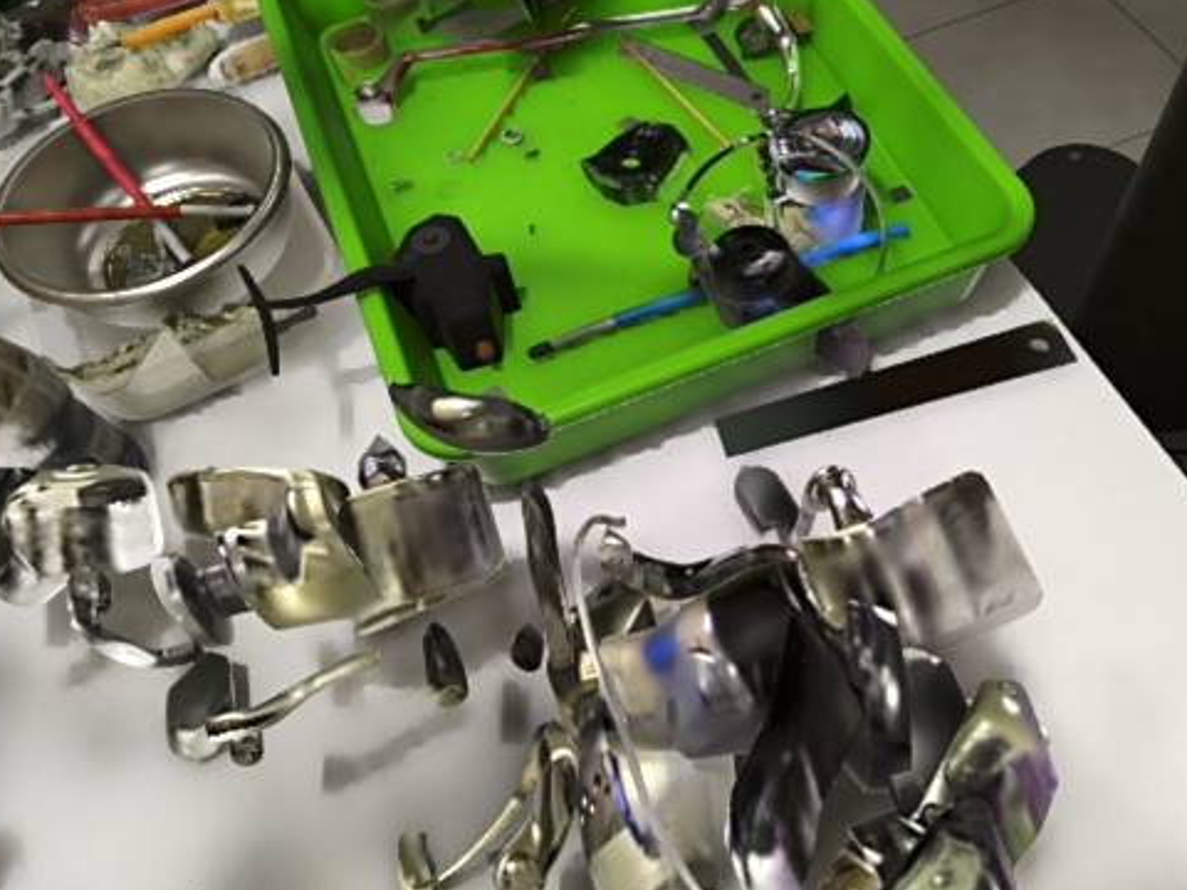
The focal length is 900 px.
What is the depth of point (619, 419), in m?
0.387
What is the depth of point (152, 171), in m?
0.476
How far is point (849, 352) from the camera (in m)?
0.395
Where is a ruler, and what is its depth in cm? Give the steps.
Pixel: (832, 401)
Edges: (719, 437), (1065, 338)
Size in the image = sqrt((1065 - 719)**2 + (437 - 338)**2) = 360 px
Real size ~ 16.5 cm
Depth = focal length * real size / size in the image = 900 * 16.5 / 360 = 41.2 cm
